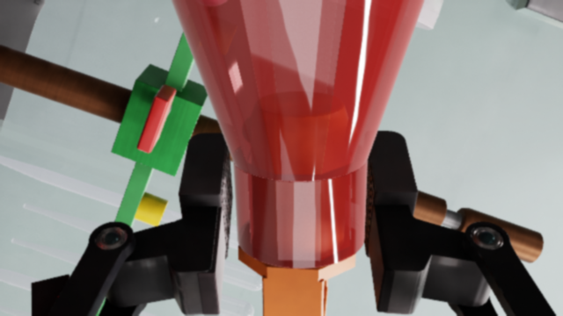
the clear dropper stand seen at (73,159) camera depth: 14.2 in
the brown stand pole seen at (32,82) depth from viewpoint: 10.3 in
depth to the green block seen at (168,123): 10.4 in
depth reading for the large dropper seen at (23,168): 14.7 in
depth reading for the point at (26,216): 31.3 in
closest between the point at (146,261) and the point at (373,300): the point at (146,261)
